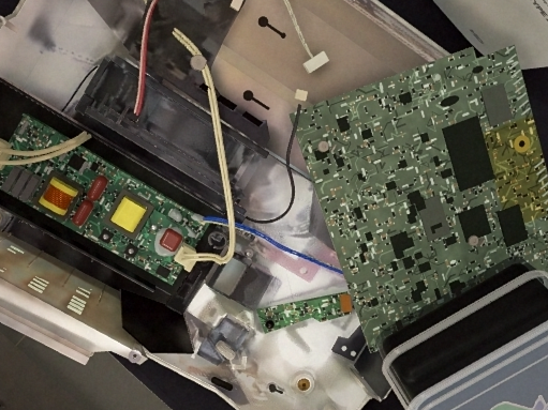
From where the picture was taken, the clear plastic box at [483, 340] is about 33 cm away.
In camera coordinates, the surface at [113, 48] has a depth of 39 cm.
The distance between the lens and the surface at [312, 114] is 35 cm.
The range from the camera to the surface at [402, 314] is 37 cm.
The camera is separated from the surface at [291, 281] by 43 cm.
From the lens, the surface at [393, 81] is about 36 cm away.
